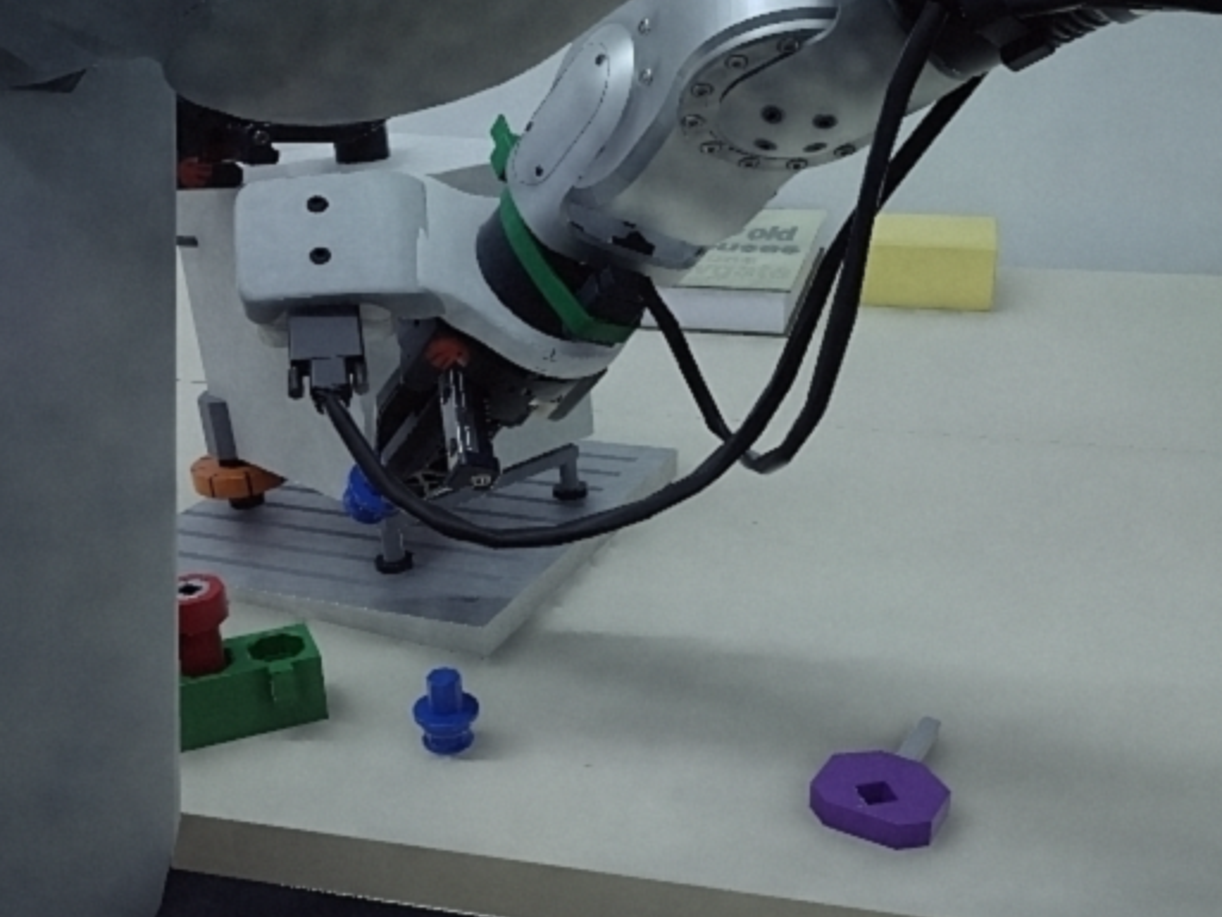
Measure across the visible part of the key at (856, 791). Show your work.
Actual size ≈ 4.2 cm
Opposite edges: (810, 798), (940, 780)
Size in pixels = sqrt((940 - 810)^2 + (798 - 780)^2) = 131 px
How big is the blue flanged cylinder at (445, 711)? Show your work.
Actual size ≈ 3.0 cm
Opposite edges: (437, 755), (453, 669)
Size in pixels = sqrt((453 - 437)^2 + (755 - 669)^2) = 87 px
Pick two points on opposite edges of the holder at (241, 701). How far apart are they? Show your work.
Actual size ≈ 3.7 cm
Opposite edges: (235, 636), (258, 735)
Size in pixels = sqrt((258 - 235)^2 + (735 - 636)^2) = 102 px
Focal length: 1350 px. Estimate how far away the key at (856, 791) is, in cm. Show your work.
Depth = focal length * actual size / size in pixels = 1350 * 4.2 / 131 = 43.3 cm
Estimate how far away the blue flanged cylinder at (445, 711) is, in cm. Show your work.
Depth = focal length * actual size / size in pixels = 1350 * 3.0 / 87 = 46.6 cm
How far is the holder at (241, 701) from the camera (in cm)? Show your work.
Depth = focal length * actual size / size in pixels = 1350 * 3.7 / 102 = 49.0 cm
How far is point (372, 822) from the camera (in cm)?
43.4
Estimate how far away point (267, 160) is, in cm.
49.2
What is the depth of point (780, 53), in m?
0.30
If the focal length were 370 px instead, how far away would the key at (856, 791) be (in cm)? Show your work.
Depth = focal length * actual size / size in pixels = 370 * 4.2 / 131 = 11.9 cm
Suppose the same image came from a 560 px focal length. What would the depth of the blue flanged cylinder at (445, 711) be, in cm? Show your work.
Depth = focal length * actual size / size in pixels = 560 * 3.0 / 87 = 19.3 cm
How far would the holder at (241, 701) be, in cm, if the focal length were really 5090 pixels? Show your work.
Depth = focal length * actual size / size in pixels = 5090 * 3.7 / 102 = 184.6 cm
